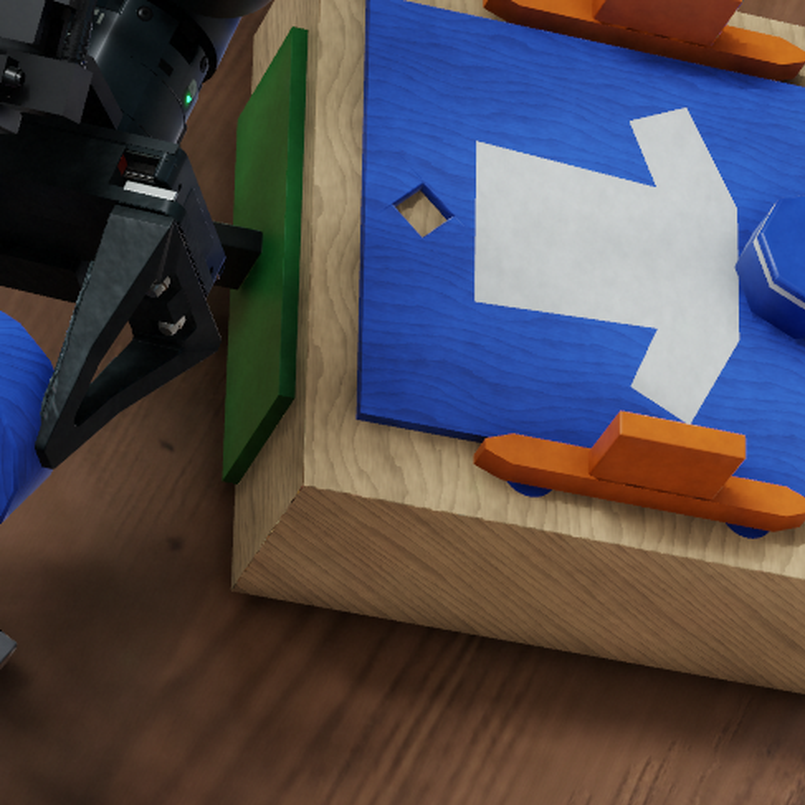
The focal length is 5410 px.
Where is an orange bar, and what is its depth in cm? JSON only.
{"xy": [650, 476], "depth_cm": 183.6}
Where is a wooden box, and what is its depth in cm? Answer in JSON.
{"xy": [531, 576], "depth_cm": 186.1}
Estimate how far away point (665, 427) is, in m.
1.819
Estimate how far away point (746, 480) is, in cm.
186.0
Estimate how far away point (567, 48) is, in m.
1.921
